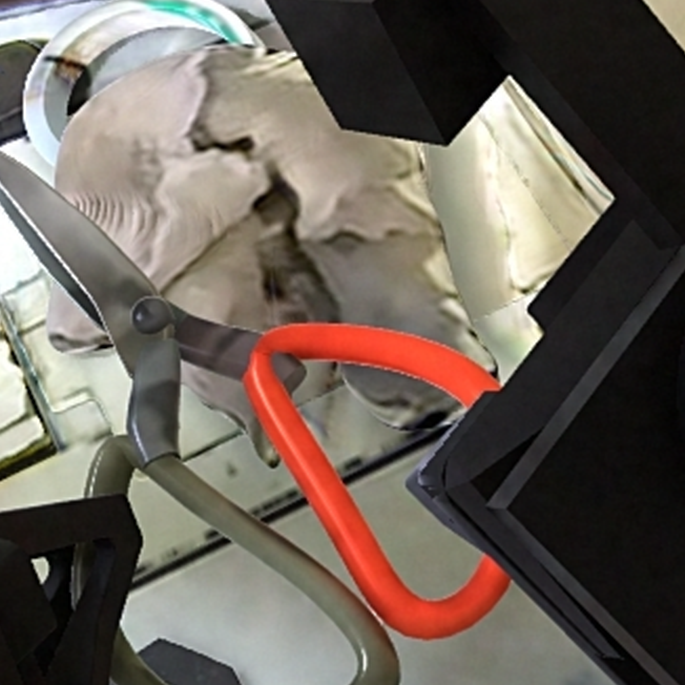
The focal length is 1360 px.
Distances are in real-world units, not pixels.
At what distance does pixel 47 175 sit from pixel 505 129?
163 mm

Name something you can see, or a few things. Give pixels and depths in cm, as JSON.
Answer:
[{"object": "large shears", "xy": [80, 270], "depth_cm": 36.9}]

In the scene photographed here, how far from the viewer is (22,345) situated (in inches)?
17.84

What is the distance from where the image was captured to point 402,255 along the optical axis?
1.399ft

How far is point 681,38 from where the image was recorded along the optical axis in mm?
367

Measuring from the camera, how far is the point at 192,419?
1.418ft

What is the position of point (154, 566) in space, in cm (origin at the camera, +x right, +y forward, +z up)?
(-5.7, 41.3, -6.8)

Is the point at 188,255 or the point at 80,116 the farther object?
the point at 80,116

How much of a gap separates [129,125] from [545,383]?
0.28 metres

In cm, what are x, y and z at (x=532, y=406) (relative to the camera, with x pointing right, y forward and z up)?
(3.0, 21.4, -1.0)

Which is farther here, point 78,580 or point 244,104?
point 244,104

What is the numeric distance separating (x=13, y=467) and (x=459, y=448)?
9.72 inches

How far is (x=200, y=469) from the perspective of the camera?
42.6cm

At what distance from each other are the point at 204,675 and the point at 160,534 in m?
0.05

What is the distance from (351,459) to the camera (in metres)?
0.42

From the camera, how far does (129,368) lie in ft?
1.16

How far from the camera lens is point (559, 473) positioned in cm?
19.2

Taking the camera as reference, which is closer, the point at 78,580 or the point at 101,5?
the point at 78,580
